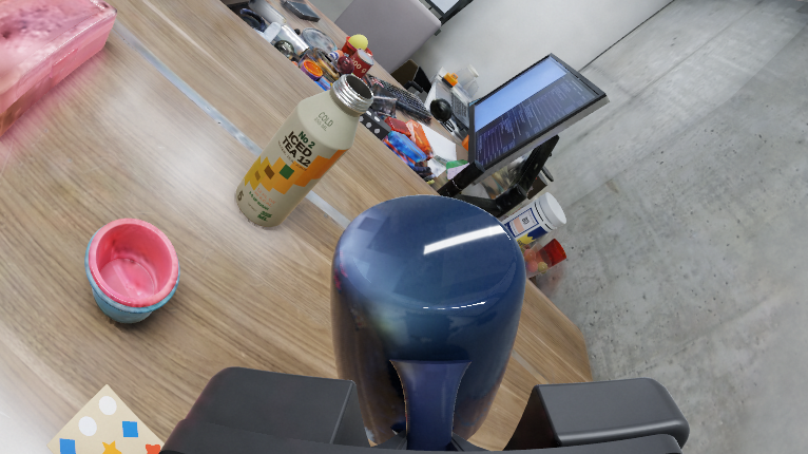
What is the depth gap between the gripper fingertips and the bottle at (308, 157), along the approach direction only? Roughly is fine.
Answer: About 23 centimetres.
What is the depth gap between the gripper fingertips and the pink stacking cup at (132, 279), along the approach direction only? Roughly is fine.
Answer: About 11 centimetres.
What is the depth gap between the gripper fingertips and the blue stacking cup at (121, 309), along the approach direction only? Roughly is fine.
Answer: About 6 centimetres.
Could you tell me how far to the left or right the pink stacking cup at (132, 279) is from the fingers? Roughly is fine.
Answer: Best guess: 24 centimetres left.
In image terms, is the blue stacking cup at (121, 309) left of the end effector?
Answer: Yes
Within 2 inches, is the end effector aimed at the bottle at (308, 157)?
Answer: No
